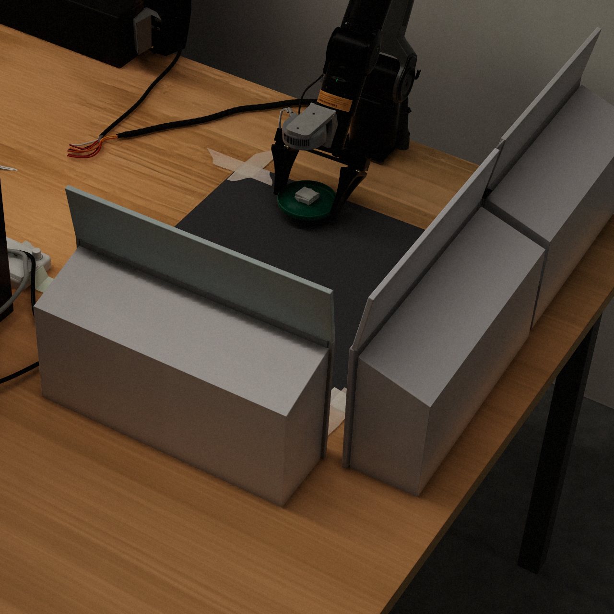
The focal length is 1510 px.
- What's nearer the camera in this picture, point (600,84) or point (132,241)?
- Point (132,241).
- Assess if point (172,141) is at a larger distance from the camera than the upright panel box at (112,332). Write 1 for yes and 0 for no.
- 1
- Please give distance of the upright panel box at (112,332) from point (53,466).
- Approximately 18 cm.
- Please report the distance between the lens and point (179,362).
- Approximately 172 cm.
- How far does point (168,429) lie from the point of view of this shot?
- Approximately 179 cm.
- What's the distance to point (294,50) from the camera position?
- Approximately 291 cm.
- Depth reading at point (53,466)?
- Approximately 180 cm.
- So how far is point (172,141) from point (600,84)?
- Approximately 77 cm.
